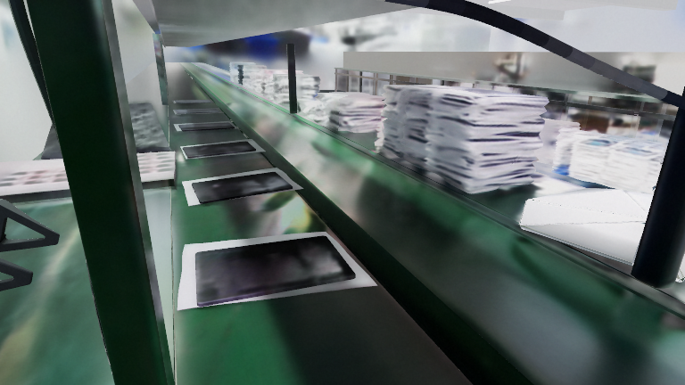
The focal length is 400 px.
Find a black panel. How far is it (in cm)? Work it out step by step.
Pixel: (251, 261)
Edge pixels: (196, 279), (341, 255)
Apparent span = sqrt((341 - 196)**2 + (279 - 255)**2) = 147 px
Physical span ~ 23.2 cm
Depth = focal length * physical span / apparent span = 400 * 23.2 / 147 = 63.1 cm
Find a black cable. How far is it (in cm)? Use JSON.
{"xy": [510, 23], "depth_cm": 35.5}
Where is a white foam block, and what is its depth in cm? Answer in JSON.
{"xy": [608, 235], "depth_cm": 66.4}
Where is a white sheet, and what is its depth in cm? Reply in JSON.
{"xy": [185, 301], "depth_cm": 55.1}
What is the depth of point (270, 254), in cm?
67.5
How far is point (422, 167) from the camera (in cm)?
121.9
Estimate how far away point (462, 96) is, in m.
1.009
